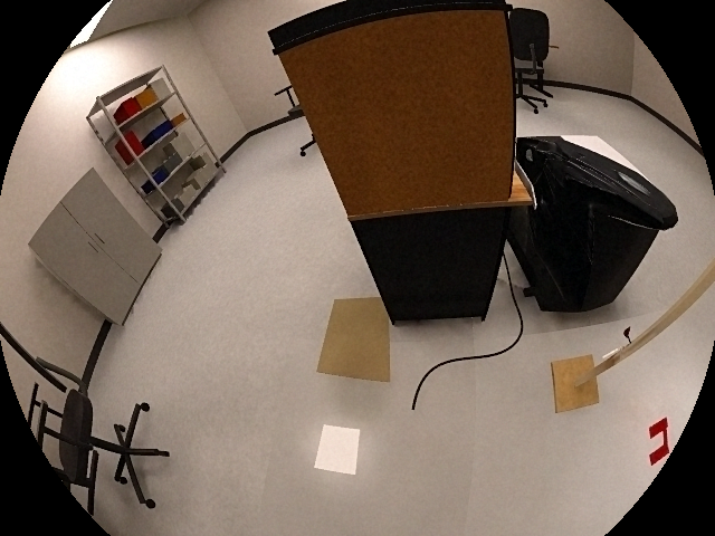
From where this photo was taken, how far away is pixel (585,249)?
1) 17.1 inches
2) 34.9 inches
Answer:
1) 17.1 inches
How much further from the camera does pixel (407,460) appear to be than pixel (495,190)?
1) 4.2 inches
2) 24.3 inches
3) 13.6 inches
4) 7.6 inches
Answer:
4) 7.6 inches
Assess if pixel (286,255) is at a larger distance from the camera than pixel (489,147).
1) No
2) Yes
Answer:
2) Yes
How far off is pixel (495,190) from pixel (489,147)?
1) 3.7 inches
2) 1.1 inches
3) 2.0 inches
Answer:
1) 3.7 inches
